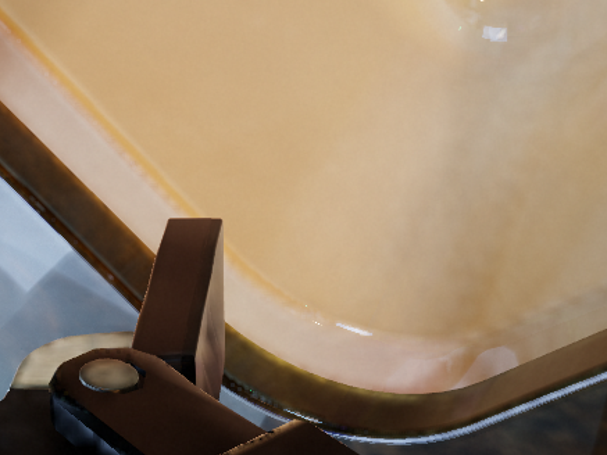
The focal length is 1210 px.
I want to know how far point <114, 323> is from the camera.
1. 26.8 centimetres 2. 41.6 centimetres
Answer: 2
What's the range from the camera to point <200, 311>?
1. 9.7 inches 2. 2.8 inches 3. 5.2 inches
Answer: 3
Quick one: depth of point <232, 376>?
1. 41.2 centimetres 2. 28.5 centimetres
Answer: 1
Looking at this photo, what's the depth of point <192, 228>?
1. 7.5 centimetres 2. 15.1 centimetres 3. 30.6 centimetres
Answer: 2
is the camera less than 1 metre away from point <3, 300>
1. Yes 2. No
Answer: 1
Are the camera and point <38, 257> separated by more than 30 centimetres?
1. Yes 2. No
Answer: 1
